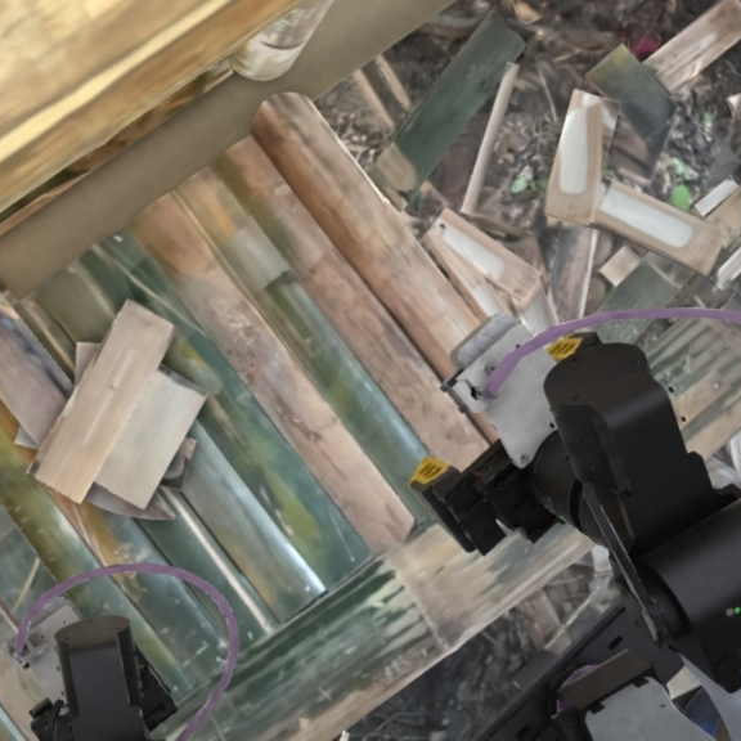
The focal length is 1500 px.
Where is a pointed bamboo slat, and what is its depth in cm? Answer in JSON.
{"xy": [5, 363], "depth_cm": 127.7}
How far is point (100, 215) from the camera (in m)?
1.305
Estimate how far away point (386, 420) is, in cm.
134.4
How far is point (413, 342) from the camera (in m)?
1.344
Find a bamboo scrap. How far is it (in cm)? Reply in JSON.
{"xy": [9, 579], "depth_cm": 128.2}
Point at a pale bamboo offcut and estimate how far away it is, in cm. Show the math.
Pixel: (156, 416)
Edge pixels: (118, 496), (184, 378)
Apparent size = √((184 − 118)² + (496 − 378)²) = 135 px
Actual size ≈ 11.9 cm
Distance = focal length × actual size / apparent size = 1500 × 11.9 / 135 = 132.2 cm
